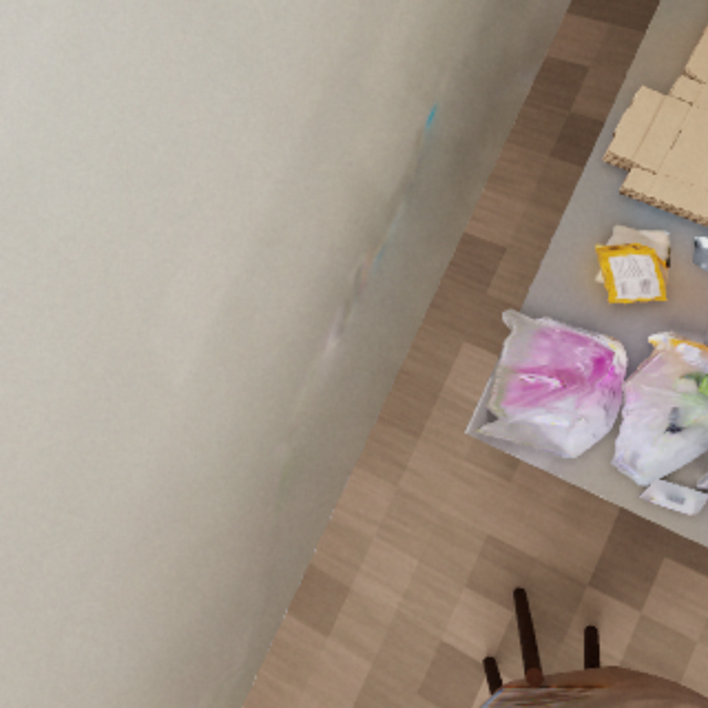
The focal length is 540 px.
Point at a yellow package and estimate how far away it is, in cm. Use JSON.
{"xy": [622, 284], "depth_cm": 81.1}
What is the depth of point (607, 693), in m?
0.97
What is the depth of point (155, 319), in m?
0.58
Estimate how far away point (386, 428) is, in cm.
162.6
